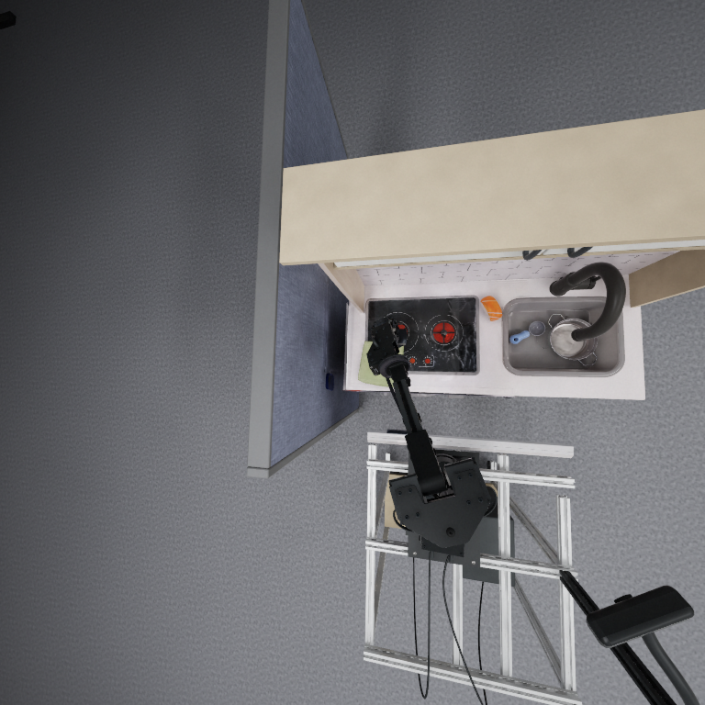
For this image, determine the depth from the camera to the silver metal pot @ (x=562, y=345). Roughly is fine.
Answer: 0.69 m
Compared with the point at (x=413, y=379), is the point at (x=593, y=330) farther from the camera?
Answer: Nope
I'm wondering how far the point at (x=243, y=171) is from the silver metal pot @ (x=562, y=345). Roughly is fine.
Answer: 1.79 m
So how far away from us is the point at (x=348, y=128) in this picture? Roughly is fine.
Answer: 1.48 m
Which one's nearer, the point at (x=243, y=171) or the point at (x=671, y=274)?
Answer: The point at (x=671, y=274)
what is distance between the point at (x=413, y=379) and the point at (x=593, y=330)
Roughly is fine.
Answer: 0.36 m
